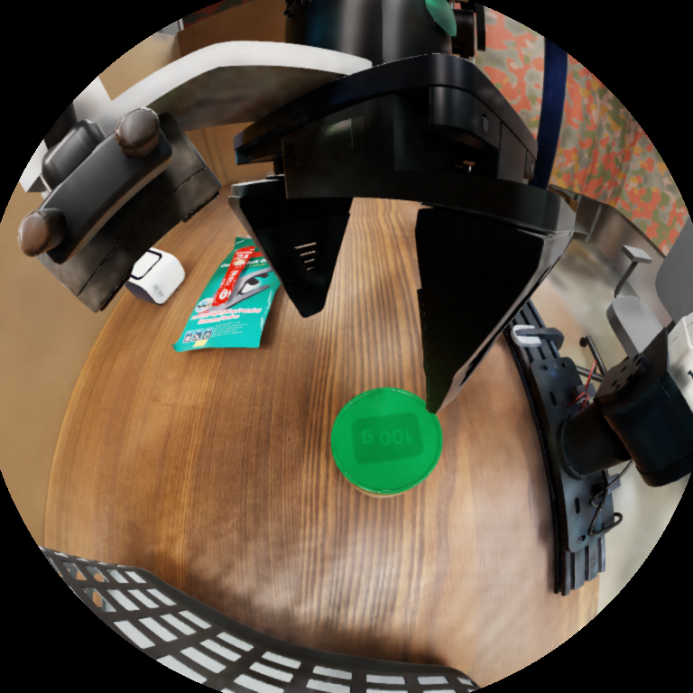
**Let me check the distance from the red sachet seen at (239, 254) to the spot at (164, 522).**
The direct distance between the red sachet seen at (239, 254) and the spot at (164, 522) works out to 0.407 m.

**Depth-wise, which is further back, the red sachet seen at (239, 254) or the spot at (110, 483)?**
Out of the red sachet seen at (239, 254) and the spot at (110, 483), the one further from the camera is the red sachet seen at (239, 254).

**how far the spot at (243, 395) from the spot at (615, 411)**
A string stretched from the spot at (243, 395) to the spot at (615, 411) would measure 0.322 m.

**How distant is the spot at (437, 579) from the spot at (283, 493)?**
Between the spot at (283, 493) and the spot at (437, 579), the distance is 0.158 m.

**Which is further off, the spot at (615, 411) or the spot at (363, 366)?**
Out of the spot at (615, 411) and the spot at (363, 366), the one further from the camera is the spot at (363, 366).

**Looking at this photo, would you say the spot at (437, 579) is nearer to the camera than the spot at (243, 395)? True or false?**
true

